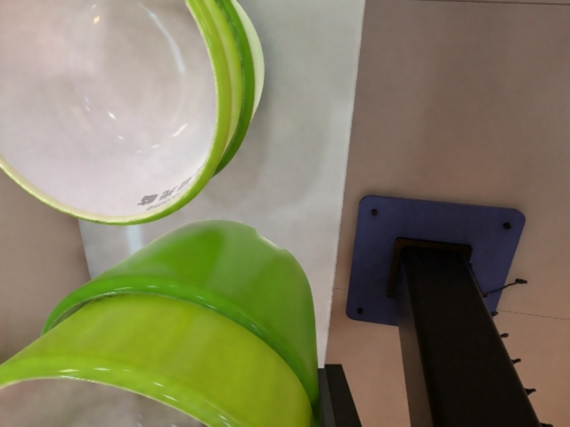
Question: Which is farther away in this picture, the spot at (x=549, y=235) or the spot at (x=338, y=333)?
Answer: The spot at (x=338, y=333), by depth.

Question: Depth to the spot at (x=296, y=140), please. (in mm)
Answer: Close to 239 millimeters.

Question: Distance of the spot at (x=516, y=422) from the lens (mm)?
Answer: Depth: 589 millimeters.

Question: I want to know how far the spot at (x=82, y=355) is from the camera. (in mm)
Answer: Roughly 95 millimeters from the viewpoint.

Question: Tell me how far it is between the spot at (x=549, y=235) and the spot at (x=82, y=355). (in mm)
Answer: It comes to 1201 millimeters.

Question: Camera-to-spot at (x=481, y=83) range (mm)?
Answer: About 910 millimeters from the camera.

